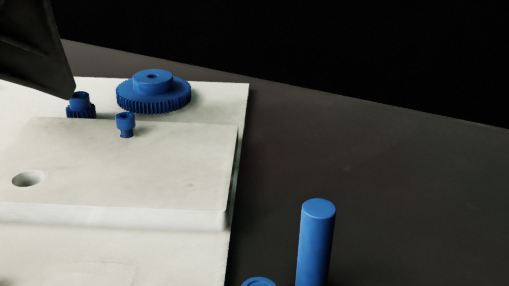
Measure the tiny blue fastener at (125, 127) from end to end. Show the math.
Physical size ~ 1.8 cm
Endpoints: (124, 111), (127, 137)
Size in pixels = sqrt((127 - 124)**2 + (137 - 111)**2) = 26 px
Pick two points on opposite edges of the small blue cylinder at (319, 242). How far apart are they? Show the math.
Physical size ~ 1.6 cm
Endpoints: (298, 241), (332, 244)
Size in pixels = sqrt((332 - 298)**2 + (244 - 241)**2) = 34 px
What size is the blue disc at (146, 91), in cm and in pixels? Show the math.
Physical size ~ 6.2 cm
Endpoints: (115, 91), (191, 91)
Size in pixels = 191 - 115 = 76 px
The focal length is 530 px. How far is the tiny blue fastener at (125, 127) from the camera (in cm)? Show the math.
Distance from the camera = focal length * physical size / size in pixels = 530 * 1.8 / 26 = 36.7 cm
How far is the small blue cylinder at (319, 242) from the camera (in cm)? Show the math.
Distance from the camera = focal length * physical size / size in pixels = 530 * 1.6 / 34 = 24.9 cm
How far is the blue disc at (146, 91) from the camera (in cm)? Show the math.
Distance from the camera = focal length * physical size / size in pixels = 530 * 6.2 / 76 = 43.2 cm
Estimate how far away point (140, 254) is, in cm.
27.5
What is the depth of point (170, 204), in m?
0.291
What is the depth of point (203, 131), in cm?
36.8
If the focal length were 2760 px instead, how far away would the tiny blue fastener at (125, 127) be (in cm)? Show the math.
Distance from the camera = focal length * physical size / size in pixels = 2760 * 1.8 / 26 = 191.1 cm
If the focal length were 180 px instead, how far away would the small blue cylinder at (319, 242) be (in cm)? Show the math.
Distance from the camera = focal length * physical size / size in pixels = 180 * 1.6 / 34 = 8.5 cm
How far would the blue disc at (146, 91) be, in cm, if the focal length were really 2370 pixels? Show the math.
Distance from the camera = focal length * physical size / size in pixels = 2370 * 6.2 / 76 = 193.3 cm
